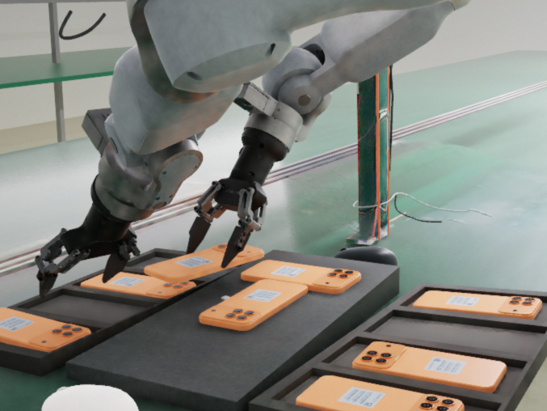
(1) Checking: how far is the phone seen at (327, 284) from the white mouse seen at (88, 406)?
Solution: Best guess: 44 cm.
(2) How much distance separates the camera from the white mouse seen at (88, 406)?
Solution: About 93 cm from the camera.
(3) How far into the scene is the phone seen at (327, 284), counting from the camera?
Solution: Approximately 127 cm.
(4) How far does the surface at (258, 94) lie from the point of view of this shot?
Solution: About 130 cm from the camera.
(5) 200 cm: is the surface at (420, 36) farther than that from the camera?
Solution: nope
(6) Looking at this photo, what's the depth of the surface at (100, 281)?
Solution: 138 cm, roughly.
